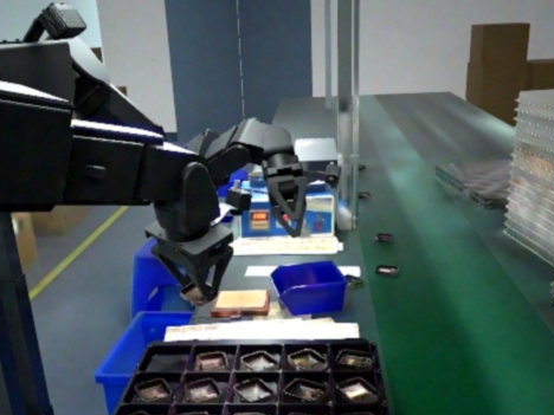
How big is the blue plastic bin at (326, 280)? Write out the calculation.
Real span ~ 13.9 cm
Edges: (275, 291), (348, 284)
Span in pixels = sqrt((348 - 275)**2 + (291 - 284)**2) = 73 px
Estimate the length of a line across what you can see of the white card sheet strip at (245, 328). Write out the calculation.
Real span ~ 24.2 cm
Edges: (165, 334), (302, 324)
Span in pixels = sqrt((302 - 165)**2 + (334 - 324)**2) = 137 px
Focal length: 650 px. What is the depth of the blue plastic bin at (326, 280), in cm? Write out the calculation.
Distance from the camera = focal length * real span / span in pixels = 650 * 13.9 / 73 = 123.8 cm
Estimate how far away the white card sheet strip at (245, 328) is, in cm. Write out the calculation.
Distance from the camera = focal length * real span / span in pixels = 650 * 24.2 / 137 = 114.8 cm
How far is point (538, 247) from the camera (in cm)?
143.1
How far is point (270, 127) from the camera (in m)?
1.21
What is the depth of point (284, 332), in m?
1.12
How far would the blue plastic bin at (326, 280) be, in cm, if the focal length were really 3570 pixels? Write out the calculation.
Distance from the camera = focal length * real span / span in pixels = 3570 * 13.9 / 73 = 679.8 cm
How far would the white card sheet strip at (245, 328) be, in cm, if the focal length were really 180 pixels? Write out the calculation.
Distance from the camera = focal length * real span / span in pixels = 180 * 24.2 / 137 = 31.8 cm
